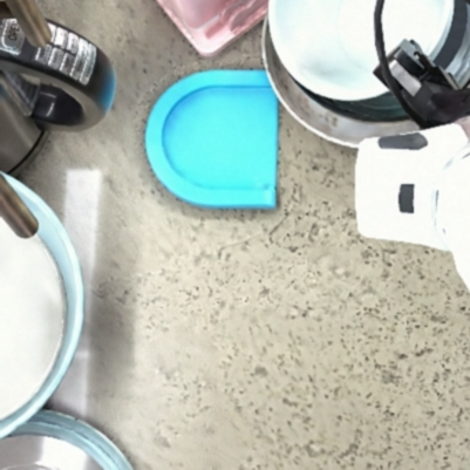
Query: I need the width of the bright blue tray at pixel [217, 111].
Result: Around 10 cm, I'd say.
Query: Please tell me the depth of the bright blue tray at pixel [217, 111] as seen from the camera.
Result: The depth is 166 cm.
